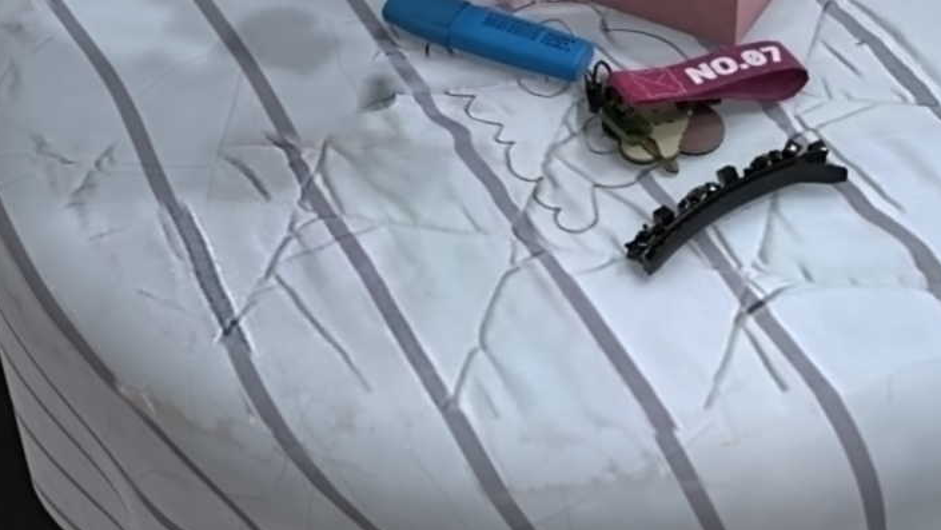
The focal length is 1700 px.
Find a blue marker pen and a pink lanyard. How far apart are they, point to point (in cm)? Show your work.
Blue marker pen: pixel (509, 46), depth ≈ 77.2 cm
Pink lanyard: pixel (765, 67), depth ≈ 74.4 cm
Gap across the image ≈ 11.3 cm
Depth gap = 77.2 - 74.4 = 2.8 cm
Straight-line distance = √(gap across the image² + depth gap²) = √(11.3² + 2.8²) = 11.6 cm
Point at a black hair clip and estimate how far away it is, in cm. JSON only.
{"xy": [789, 174], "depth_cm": 71.7}
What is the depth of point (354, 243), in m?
0.726
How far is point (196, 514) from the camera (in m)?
0.761
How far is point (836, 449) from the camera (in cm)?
65.5
